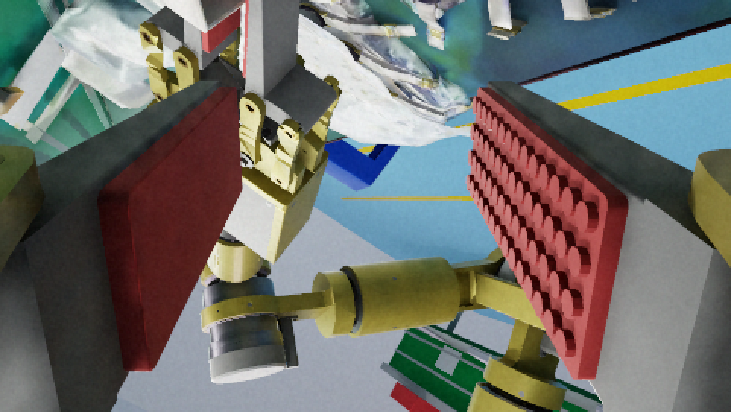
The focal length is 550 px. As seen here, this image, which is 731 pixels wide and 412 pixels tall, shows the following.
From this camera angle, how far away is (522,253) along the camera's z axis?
0.262 feet

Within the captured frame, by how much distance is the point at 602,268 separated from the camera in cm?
5.6

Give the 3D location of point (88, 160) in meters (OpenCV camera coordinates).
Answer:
(-0.030, -0.005, 0.058)

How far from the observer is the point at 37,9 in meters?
1.052

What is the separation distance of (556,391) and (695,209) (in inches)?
20.78

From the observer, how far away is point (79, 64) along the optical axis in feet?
4.597

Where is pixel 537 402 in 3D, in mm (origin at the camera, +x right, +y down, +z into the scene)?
(152, 175, 519)

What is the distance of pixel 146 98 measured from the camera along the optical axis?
1.543 metres

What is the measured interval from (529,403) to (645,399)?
0.519 m

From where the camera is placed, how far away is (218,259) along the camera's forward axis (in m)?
0.410

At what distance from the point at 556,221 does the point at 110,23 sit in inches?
41.40

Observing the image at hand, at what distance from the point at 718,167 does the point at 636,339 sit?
18mm

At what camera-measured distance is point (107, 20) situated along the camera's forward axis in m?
0.944

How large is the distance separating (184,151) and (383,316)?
1.487ft

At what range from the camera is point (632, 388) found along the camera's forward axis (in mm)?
54

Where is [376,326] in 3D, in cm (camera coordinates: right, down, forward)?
(0.8, 10.8, 51.1)

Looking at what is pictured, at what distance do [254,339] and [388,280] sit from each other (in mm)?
136

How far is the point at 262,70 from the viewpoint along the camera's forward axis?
20.7 centimetres
